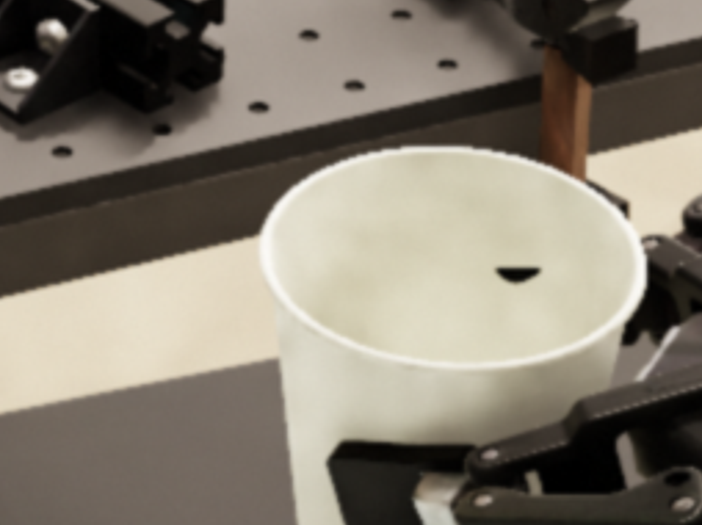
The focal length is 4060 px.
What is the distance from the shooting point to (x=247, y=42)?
1184mm

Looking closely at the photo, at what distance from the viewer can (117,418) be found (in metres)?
1.06

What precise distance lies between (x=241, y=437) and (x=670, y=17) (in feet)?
0.74

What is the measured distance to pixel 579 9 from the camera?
1.15m

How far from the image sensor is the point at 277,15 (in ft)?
3.93

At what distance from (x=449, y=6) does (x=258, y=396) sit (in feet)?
0.59

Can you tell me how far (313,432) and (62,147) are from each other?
213 mm

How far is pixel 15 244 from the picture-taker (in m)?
1.12

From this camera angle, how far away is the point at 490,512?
886 millimetres

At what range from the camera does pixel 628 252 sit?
955 millimetres

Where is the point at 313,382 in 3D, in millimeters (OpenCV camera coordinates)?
(-9, 28, 936)

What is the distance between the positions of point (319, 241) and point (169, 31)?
0.599 feet

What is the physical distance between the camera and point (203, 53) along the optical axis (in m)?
1.16

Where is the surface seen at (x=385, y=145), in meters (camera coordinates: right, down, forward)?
(0.010, -0.034, 1.166)

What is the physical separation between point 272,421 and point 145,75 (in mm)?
130

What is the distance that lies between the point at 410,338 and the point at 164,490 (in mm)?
82

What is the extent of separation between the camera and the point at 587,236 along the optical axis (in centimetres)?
97.4

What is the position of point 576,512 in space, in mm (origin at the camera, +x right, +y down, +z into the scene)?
(49, 54, 877)
